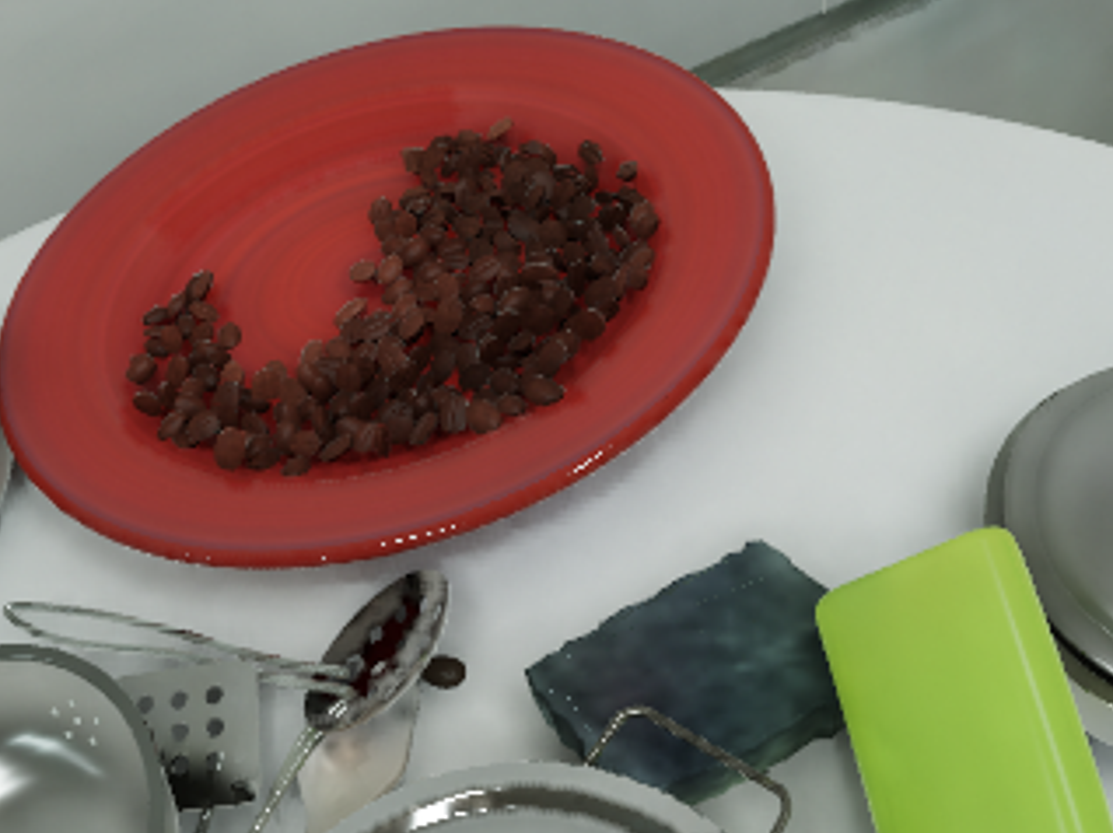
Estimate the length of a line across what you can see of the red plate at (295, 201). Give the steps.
Real size: about 24.8 cm
Opposite edges: (0, 425), (769, 169)
Size in the image = sqrt((769 - 0)^2 + (425 - 169)^2) = 810 px
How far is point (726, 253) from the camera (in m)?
0.31
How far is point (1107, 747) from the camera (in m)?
0.21
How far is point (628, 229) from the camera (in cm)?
35.1
